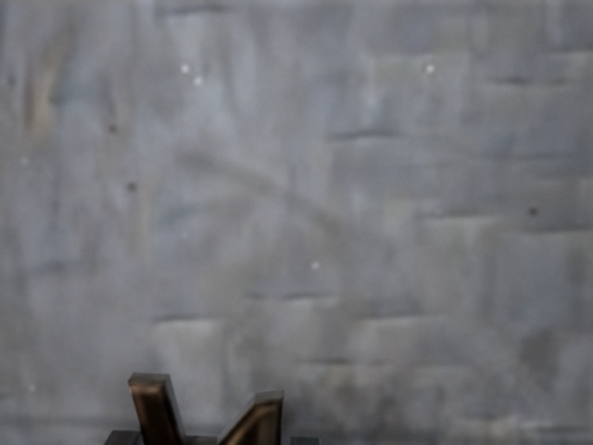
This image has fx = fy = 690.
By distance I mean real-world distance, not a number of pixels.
Judging from the image, how far is point (x=538, y=70) from point (x=278, y=32)?
My estimate is 6.6cm.
Checking: how far is point (x=570, y=83) from my camera right now?
About 17.3cm.
How far away does point (x=287, y=192) sit from the point where this was shot?
That's 17.6cm.
What is the distance between point (x=524, y=98) and point (x=21, y=27), measured point to point?
My estimate is 12.6cm.
Please tell me the depth of point (x=147, y=253) as seen from the camera.
17.8cm or so.
From the camera, how far is point (x=21, y=27)?
It's about 16.9cm away.
